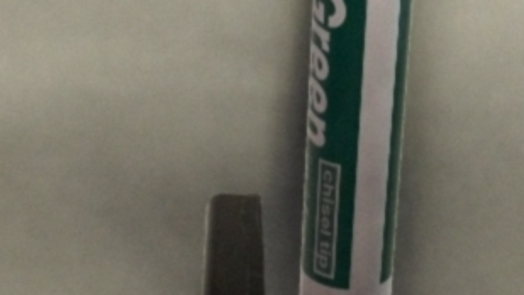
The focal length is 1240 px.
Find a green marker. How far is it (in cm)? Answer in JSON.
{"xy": [368, 139], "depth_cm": 22.4}
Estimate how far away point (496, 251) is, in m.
0.253
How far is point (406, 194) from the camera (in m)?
0.248
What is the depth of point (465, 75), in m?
0.240
